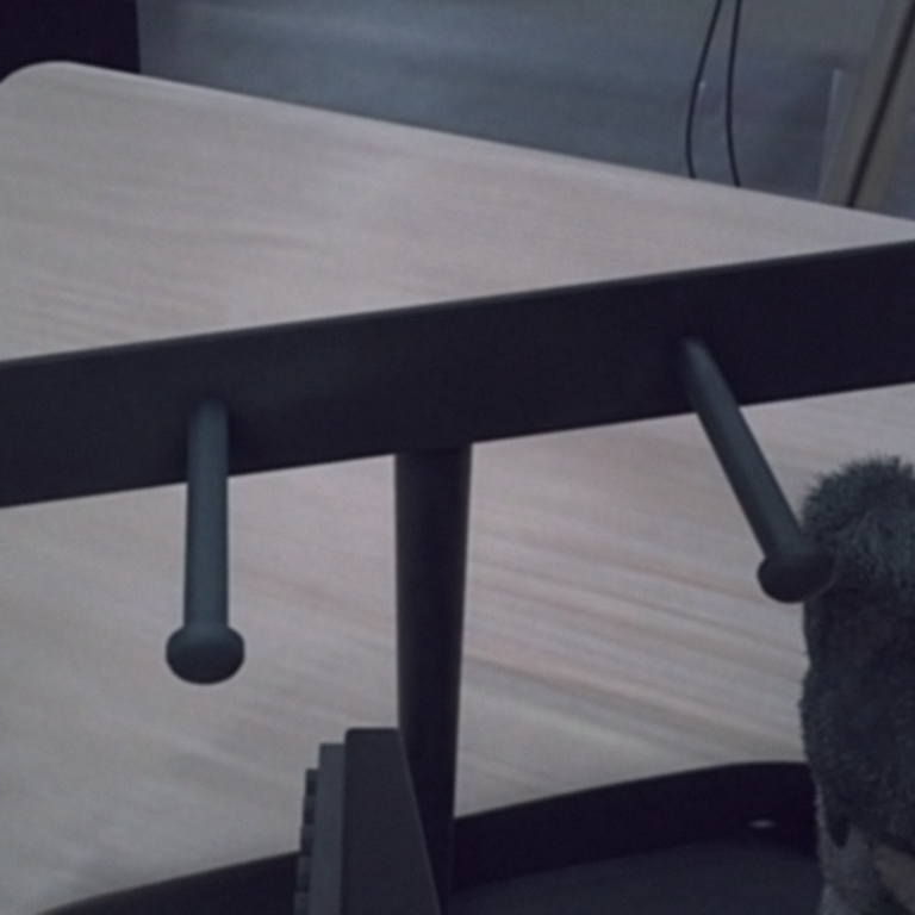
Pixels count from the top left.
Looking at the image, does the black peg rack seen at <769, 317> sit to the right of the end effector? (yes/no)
yes

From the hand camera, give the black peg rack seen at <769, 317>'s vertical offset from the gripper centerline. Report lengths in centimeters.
Looks like 3.4 cm up.

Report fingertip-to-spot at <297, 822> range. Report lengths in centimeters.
I estimate 22.6 cm.

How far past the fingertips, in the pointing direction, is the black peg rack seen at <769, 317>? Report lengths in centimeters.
I'd say 7.2 cm.

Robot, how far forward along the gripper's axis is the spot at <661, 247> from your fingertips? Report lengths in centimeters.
Something like 41.6 cm.

